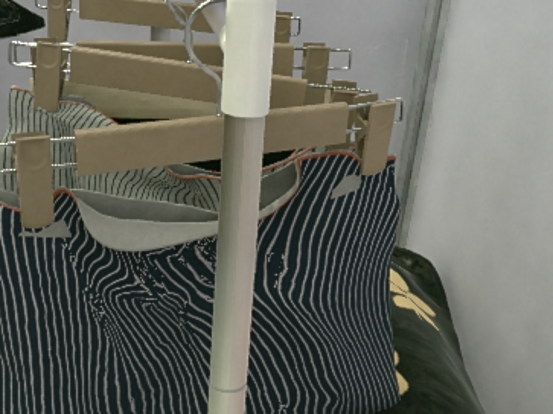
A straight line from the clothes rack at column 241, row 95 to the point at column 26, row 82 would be 79.4 cm long.
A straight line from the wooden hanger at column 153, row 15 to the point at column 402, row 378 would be 44.2 cm long.
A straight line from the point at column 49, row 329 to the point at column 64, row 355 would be 2.6 cm long.
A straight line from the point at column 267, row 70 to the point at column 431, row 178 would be 74.2 cm long.
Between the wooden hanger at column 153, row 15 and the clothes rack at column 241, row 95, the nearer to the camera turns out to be the clothes rack.
